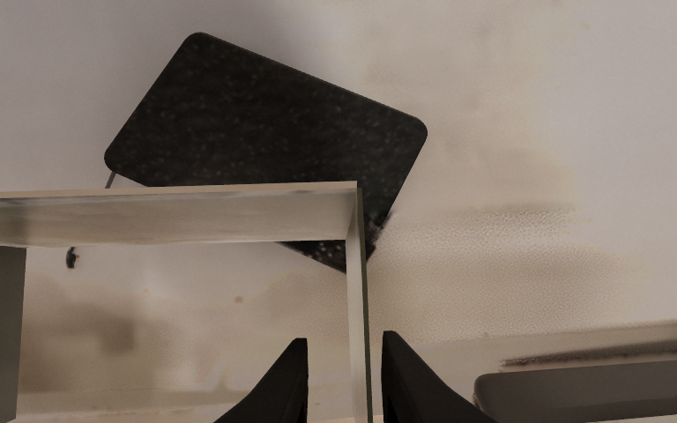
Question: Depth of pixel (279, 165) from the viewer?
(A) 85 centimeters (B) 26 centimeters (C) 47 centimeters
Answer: (C)

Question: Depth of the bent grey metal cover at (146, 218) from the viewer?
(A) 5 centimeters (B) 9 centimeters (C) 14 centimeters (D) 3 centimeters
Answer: (C)

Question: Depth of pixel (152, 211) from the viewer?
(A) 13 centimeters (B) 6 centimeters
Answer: (A)

